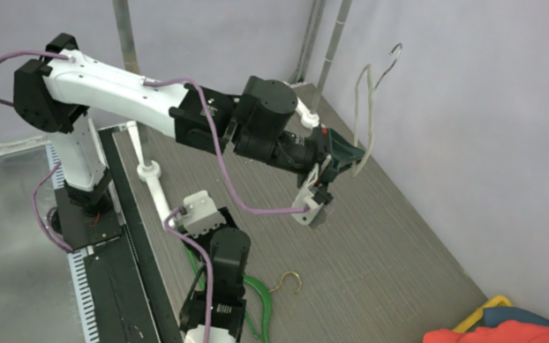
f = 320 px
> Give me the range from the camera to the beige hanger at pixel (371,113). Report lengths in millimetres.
516
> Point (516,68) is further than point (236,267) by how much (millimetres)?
166
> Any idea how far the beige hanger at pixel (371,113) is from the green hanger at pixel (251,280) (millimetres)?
475
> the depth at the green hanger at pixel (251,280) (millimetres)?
759
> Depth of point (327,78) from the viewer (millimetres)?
1125
